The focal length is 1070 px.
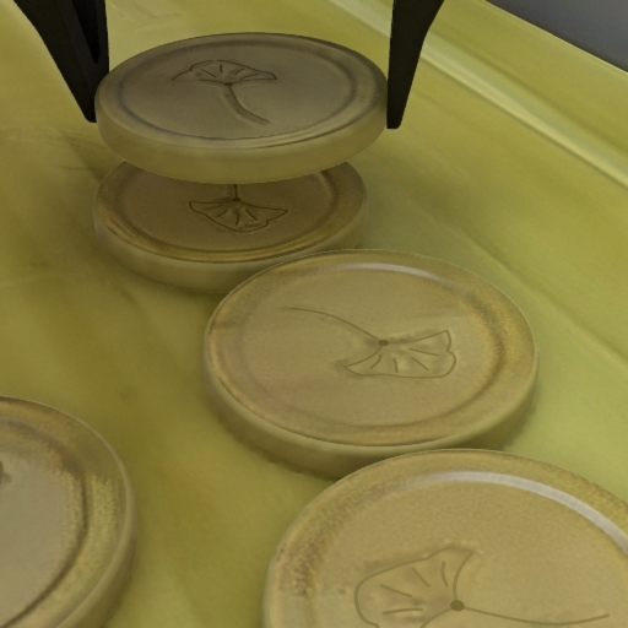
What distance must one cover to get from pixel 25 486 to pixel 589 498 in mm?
112

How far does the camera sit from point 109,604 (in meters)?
0.195

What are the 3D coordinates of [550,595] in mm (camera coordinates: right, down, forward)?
(42, 50, 191)

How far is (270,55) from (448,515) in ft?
0.511

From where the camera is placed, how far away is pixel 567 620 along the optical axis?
186mm

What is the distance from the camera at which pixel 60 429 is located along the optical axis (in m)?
0.225

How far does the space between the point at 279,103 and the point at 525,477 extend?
12.2cm

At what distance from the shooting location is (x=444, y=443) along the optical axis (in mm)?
223

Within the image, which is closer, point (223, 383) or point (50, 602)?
point (50, 602)

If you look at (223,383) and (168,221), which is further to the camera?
(168,221)

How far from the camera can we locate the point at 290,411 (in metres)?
0.230

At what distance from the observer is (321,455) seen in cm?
22.3

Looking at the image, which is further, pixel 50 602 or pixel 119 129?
pixel 119 129

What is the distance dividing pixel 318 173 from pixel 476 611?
164 mm

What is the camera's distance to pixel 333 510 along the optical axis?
0.206 m

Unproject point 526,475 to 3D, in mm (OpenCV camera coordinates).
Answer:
(43, 32, 214)

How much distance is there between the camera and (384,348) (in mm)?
250

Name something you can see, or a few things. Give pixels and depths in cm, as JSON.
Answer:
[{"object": "wooden coaster", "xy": [231, 129], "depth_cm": 26.8}]
